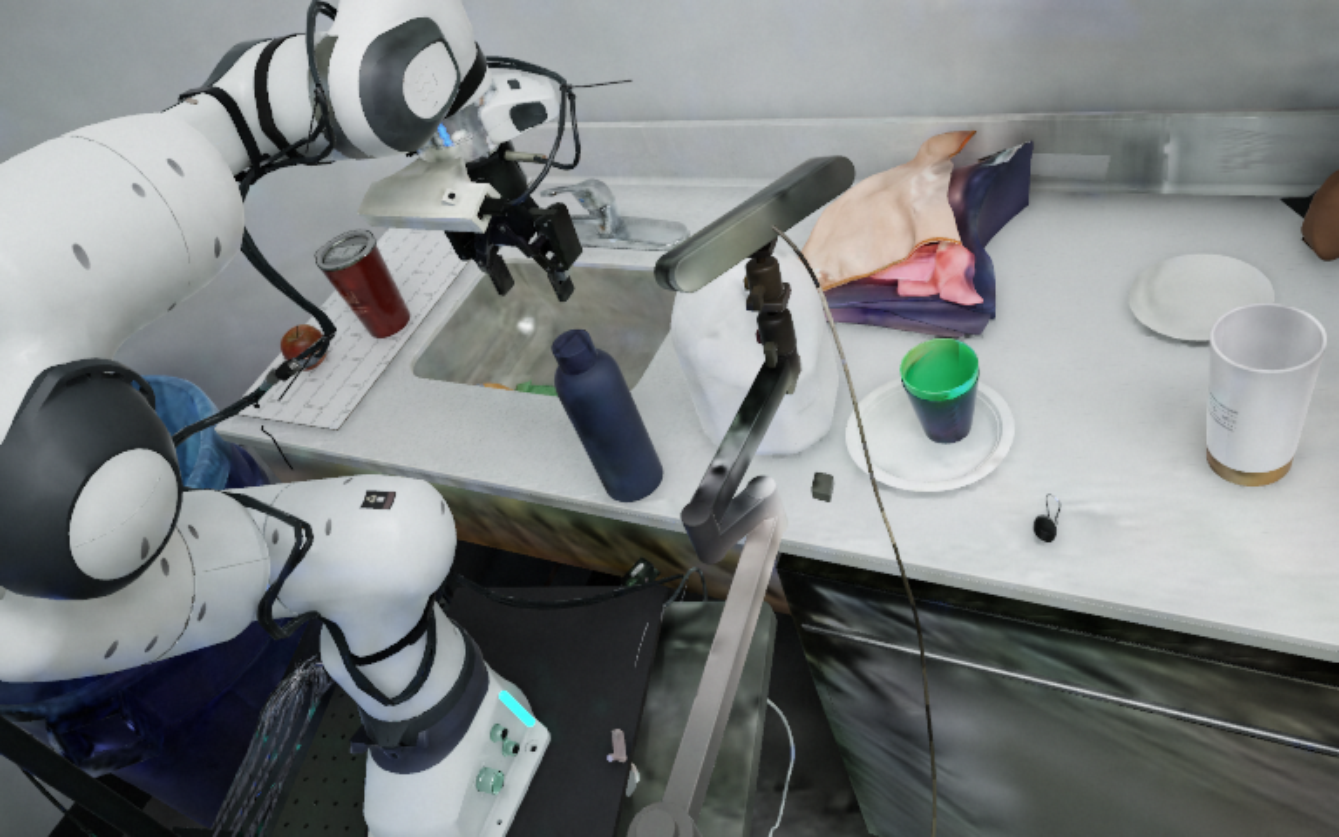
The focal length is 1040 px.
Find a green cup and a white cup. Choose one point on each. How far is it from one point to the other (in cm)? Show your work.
Green cup: pixel (938, 363), depth ≈ 111.1 cm
White cup: pixel (1247, 387), depth ≈ 89.0 cm
Gap across the image ≈ 20.9 cm
Depth gap = 111.1 - 89.0 = 22.1 cm
Straight-line distance = √(gap across the image² + depth gap²) = √(20.9² + 22.1²) = 30.4 cm
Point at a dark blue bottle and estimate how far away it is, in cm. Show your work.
Position in the image: (611, 419)
Opposite edges: (580, 442), (639, 413)
Span in pixels = √((639 - 580)² + (442 - 413)²) = 66 px
True span ≈ 7.2 cm
Distance from the camera = focal length · true span / span in pixels = 1040 · 7.2 / 66 = 113.5 cm
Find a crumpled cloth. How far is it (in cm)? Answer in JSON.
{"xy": [890, 201], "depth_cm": 132.1}
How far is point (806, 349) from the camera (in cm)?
110.0
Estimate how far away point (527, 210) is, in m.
0.94
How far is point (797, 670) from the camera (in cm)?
198.1
